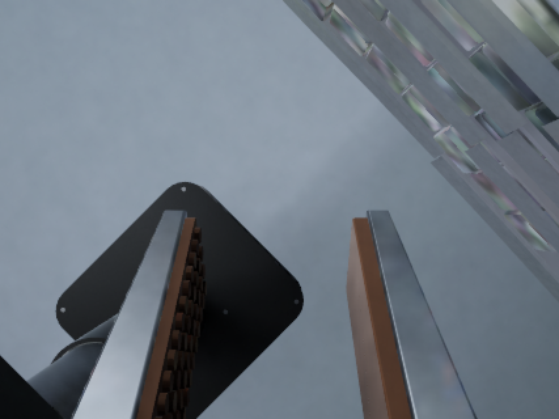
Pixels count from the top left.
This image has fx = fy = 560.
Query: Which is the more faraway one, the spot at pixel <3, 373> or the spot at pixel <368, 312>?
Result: The spot at pixel <3, 373>.
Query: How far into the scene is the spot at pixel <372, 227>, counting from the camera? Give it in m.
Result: 0.11 meters.
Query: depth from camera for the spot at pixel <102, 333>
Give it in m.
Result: 0.92 meters.
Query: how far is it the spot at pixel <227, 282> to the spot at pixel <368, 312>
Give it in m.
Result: 1.41 meters.
